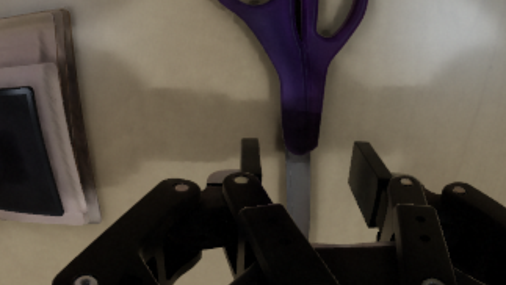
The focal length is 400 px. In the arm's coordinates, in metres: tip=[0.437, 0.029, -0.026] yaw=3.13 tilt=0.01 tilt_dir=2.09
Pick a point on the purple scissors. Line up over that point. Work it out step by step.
Purple scissors: pixel (312, 61)
Going straight down, the gripper lands at: (298, 143)
Gap right in the picture: about 0.003 m
Gap up in the picture: about 0.040 m
Picture right, in the arm's axes = (cos(yaw), sin(yaw)) = (cos(3.13), sin(3.13)) = (-1.000, 0.012)
Picture up, in the arm's axes = (-sin(yaw), cos(yaw)) = (-0.012, -1.000)
Move = gap right * picture right + gap up * picture up = 0.003 * (-1.000, 0.012) + 0.040 * (-0.012, -1.000) = (-0.003, -0.040) m
Target = tip + move = (0.437, 0.029) + (-0.003, -0.040) = (0.434, -0.011) m
Distance to move = sqrt((-0.003)^2 + (-0.040)^2) = 0.040 m
Lined up before moving (within 0.02 m)? 0.040 >= 0.02, so no
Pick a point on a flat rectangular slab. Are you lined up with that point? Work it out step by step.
Flat rectangular slab: pixel (33, 107)
Going straight down, the gripper lands at: (298, 143)
Gap right in the picture: about -0.129 m
Gap up in the picture: about 0.017 m
Picture right, in the arm's axes = (cos(yaw), sin(yaw)) = (cos(3.13), sin(3.13)) = (-1.000, 0.012)
Picture up, in the arm's axes = (-sin(yaw), cos(yaw)) = (-0.012, -1.000)
Move = gap right * picture right + gap up * picture up = -0.129 * (-1.000, 0.012) + 0.017 * (-0.012, -1.000) = (0.129, -0.019) m
Target = tip + move = (0.437, 0.029) + (0.129, -0.019) = (0.566, 0.010) m
Distance to move = sqrt(0.129^2 + (-0.019)^2) = 0.130 m
Lined up (within 0.02 m)? 0.130 >= 0.02, so no
